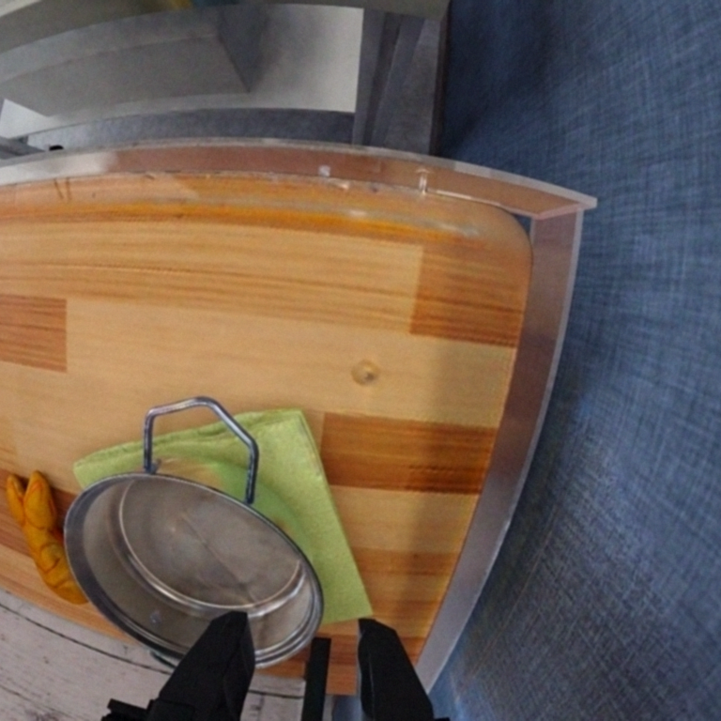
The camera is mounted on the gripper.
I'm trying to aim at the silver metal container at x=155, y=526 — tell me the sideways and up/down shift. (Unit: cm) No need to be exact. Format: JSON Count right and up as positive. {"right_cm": -7, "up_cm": 1}
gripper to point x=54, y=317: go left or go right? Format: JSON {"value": "left"}
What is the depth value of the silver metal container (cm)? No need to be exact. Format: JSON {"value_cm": 15}
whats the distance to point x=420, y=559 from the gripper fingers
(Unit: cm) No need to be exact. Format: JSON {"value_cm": 7}
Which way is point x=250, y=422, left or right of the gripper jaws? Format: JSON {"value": "left"}
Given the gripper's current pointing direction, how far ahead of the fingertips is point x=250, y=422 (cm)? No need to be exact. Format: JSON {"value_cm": 5}
